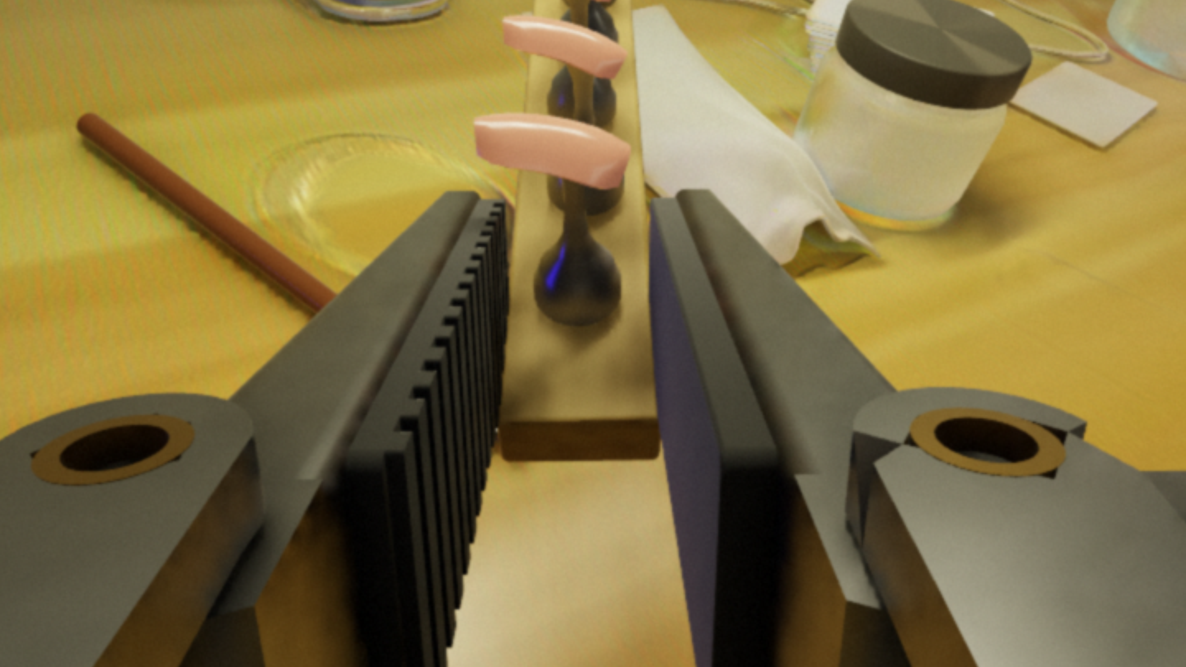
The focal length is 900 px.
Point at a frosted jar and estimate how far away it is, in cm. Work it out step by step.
Location: (857, 155)
Opposite edges: (800, 112), (974, 171)
Size in pixels = sqrt((974 - 800)^2 + (171 - 112)^2) = 184 px
Physical size ≈ 5.2 cm
Depth = focal length * physical size / size in pixels = 900 * 5.2 / 184 = 25.4 cm
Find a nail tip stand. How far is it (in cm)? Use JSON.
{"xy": [585, 289], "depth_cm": 10.3}
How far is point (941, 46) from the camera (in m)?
0.236
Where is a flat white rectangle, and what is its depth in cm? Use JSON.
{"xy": [1058, 97], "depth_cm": 33.4}
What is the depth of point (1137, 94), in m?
0.347
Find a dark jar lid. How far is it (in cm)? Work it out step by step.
Location: (994, 63)
Opposite edges: (841, 19), (1022, 79)
Size in pixels = sqrt((1022 - 841)^2 + (79 - 19)^2) = 191 px
Physical size ≈ 4.9 cm
Depth = focal length * physical size / size in pixels = 900 * 4.9 / 191 = 23.1 cm
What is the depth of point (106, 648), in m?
0.026
